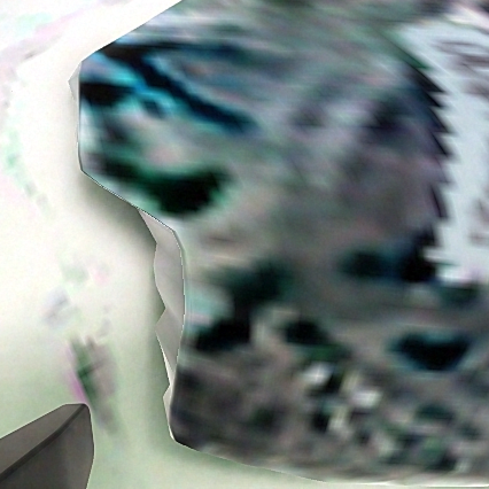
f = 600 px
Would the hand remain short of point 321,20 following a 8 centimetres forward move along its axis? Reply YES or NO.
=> NO
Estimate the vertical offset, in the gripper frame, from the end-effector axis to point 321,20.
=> You'd move 7.3 centimetres up.
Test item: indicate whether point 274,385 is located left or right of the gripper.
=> From what I can see, left.
